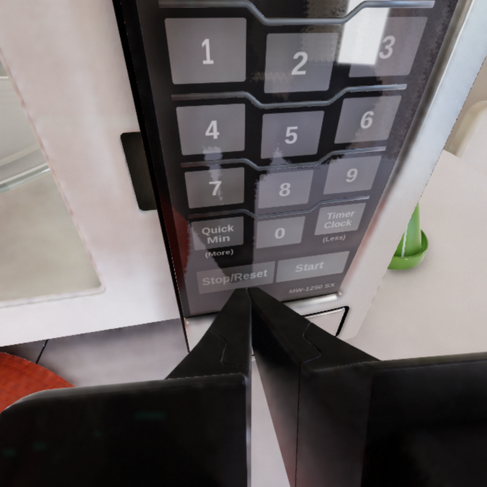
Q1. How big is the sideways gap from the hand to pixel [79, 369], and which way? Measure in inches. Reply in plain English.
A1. The lateral move that lines the hand up with pixel [79, 369] is 3.6 in to the left.

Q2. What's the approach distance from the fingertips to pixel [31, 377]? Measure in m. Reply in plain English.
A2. The along-axis distance from the fingertips to pixel [31, 377] works out to 0.047 m.

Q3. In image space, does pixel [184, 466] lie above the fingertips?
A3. No.

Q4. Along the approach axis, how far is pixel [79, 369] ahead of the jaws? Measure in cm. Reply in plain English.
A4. Counting only the direction the gripper points, pixel [79, 369] is ahead of the jaw tips by 5.2 cm.

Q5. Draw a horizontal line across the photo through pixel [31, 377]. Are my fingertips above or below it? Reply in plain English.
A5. The fingertips appear above pixel [31, 377] in the photo.

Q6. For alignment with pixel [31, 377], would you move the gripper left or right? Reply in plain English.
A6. To center on pixel [31, 377], the arm must translate left.

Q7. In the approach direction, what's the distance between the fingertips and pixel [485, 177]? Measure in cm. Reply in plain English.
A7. In the gripper's forward direction, the gap from the tips to pixel [485, 177] measures 23.2 cm.

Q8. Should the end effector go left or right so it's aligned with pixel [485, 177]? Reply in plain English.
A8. Horizontally, pixel [485, 177] is offset from the gripper to the right.

